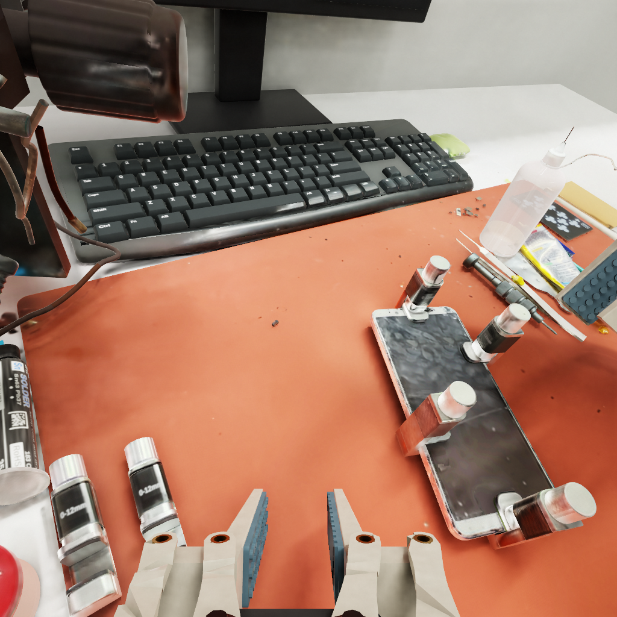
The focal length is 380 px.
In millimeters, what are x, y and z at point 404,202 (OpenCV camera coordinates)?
(108, -121, 434)

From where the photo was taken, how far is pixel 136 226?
310mm

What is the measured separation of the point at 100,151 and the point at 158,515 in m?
0.33

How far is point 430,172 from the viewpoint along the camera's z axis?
0.47 meters

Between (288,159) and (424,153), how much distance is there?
190 mm

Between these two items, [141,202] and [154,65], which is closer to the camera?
[154,65]

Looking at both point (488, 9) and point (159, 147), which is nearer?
point (159, 147)

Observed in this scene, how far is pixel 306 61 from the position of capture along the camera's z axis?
0.56m

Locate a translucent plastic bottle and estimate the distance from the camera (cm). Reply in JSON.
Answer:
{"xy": [508, 240], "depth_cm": 38.7}

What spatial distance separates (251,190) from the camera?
369 millimetres

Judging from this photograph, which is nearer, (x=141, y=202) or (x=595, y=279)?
(x=595, y=279)

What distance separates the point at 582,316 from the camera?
188mm

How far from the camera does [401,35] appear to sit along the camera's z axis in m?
0.61

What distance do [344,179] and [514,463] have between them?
0.31 m

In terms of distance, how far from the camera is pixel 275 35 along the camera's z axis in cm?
51.2

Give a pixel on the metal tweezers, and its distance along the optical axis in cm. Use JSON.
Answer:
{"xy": [519, 281], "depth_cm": 35.9}

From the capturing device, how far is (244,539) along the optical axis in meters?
0.13

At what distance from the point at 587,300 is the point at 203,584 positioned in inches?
7.80

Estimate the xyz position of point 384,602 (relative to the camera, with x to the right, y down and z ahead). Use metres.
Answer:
(0.023, 0.088, 0.114)
